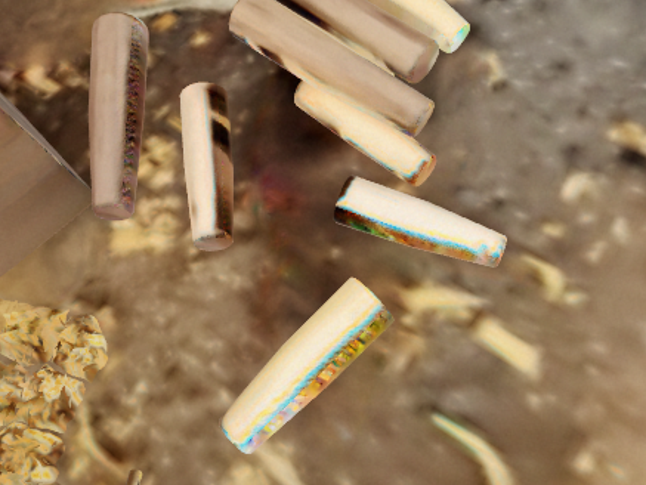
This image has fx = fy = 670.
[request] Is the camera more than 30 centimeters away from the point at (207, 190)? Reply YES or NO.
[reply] YES
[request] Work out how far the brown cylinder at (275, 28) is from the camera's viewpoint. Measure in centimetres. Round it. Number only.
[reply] 58
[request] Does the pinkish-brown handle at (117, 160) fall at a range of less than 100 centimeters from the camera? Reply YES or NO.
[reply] YES
